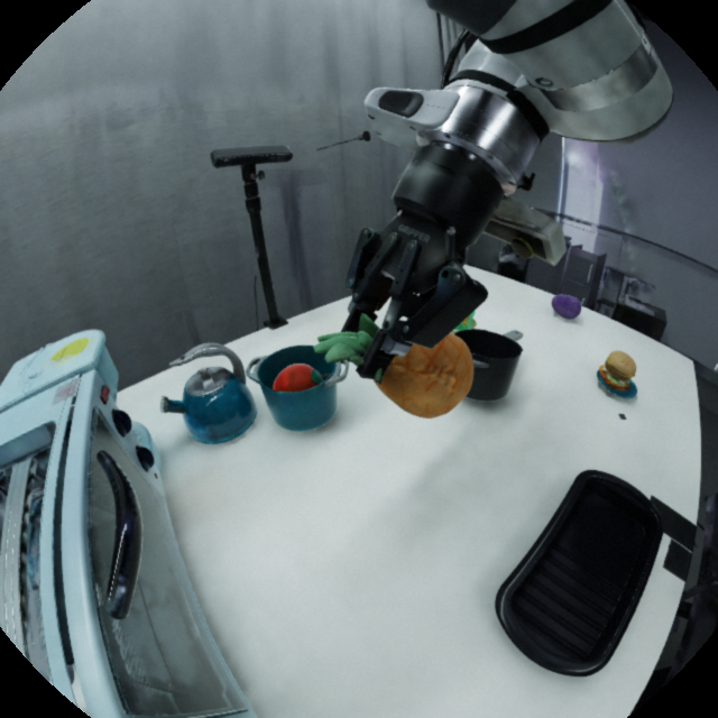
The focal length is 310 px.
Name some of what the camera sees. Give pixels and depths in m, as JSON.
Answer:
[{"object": "teal kettle", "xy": [230, 411], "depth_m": 0.410}, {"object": "kitchenware", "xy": [206, 384], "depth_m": 0.399}, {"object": "purple toy", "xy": [565, 310], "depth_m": 0.676}, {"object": "toy hamburger", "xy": [614, 365], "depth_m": 0.438}, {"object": "black baking pan", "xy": [553, 596], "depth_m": 0.205}]

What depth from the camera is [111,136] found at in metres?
0.536

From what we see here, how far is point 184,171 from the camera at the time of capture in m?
0.741

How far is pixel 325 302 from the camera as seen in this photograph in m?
1.449

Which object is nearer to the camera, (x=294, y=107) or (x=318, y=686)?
(x=318, y=686)

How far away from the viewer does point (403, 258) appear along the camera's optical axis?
207 millimetres

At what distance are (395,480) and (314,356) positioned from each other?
0.746ft

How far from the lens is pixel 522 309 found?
2.466 ft

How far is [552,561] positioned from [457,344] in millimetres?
266

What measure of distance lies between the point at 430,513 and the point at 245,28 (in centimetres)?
149.0

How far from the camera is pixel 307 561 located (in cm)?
27.5

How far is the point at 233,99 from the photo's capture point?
75.0 centimetres

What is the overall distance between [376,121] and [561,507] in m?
0.422

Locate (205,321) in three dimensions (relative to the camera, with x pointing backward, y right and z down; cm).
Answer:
(-101.3, -55.1, -13.5)

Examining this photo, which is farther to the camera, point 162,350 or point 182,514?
point 162,350

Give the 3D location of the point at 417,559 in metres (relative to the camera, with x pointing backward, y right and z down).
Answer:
(-0.273, 0.062, 0.210)

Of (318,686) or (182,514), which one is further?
(182,514)

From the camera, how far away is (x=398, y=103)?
165mm
